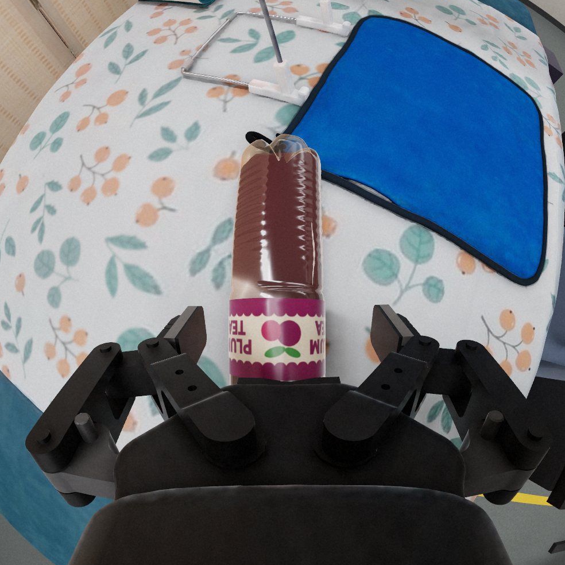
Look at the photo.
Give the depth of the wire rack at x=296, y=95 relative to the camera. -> 0.241 m
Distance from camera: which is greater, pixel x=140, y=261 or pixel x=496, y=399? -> Pixel x=140, y=261
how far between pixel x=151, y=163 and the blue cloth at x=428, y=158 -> 0.263 m
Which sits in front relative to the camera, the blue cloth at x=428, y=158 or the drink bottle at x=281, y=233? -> The drink bottle
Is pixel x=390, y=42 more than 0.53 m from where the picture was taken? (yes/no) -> No
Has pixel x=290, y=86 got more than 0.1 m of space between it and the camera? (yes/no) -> Yes
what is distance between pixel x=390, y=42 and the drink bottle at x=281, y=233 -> 0.312 m
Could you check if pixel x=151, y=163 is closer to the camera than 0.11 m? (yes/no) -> No
